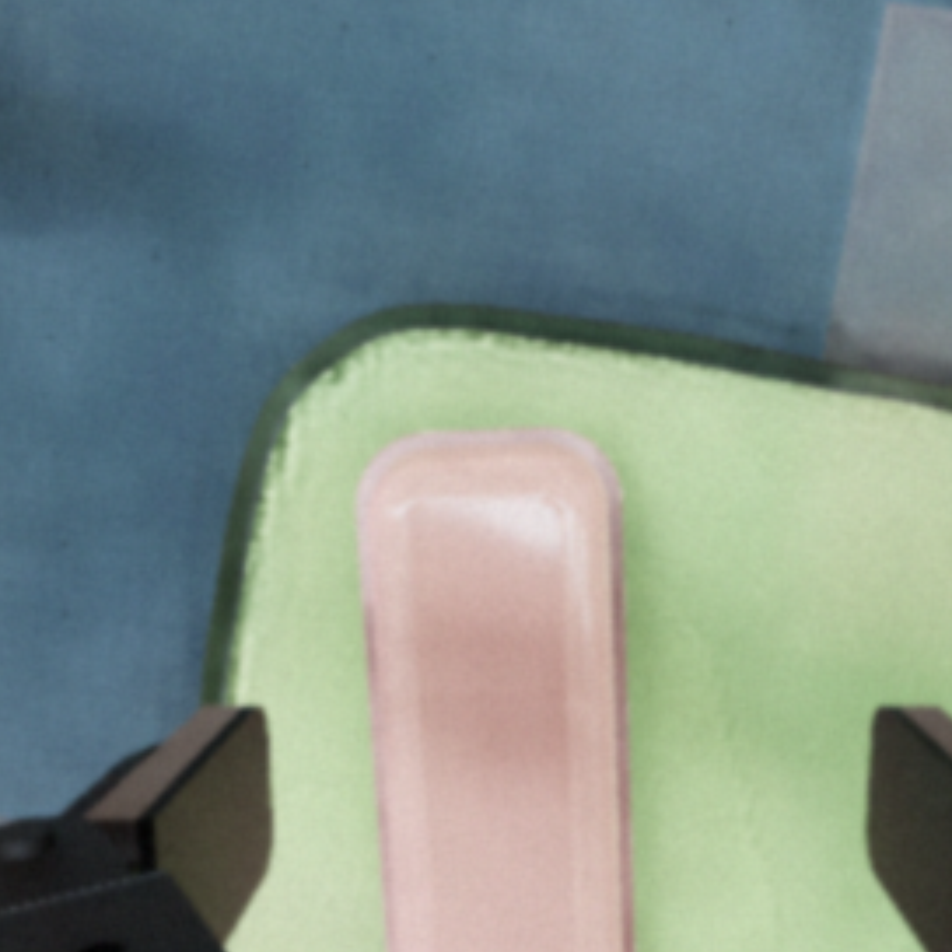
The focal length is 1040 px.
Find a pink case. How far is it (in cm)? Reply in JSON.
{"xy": [505, 799], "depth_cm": 19.5}
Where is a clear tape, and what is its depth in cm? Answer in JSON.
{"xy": [932, 225], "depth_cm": 20.7}
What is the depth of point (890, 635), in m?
0.216
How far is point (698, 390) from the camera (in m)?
0.208
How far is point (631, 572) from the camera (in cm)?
21.4
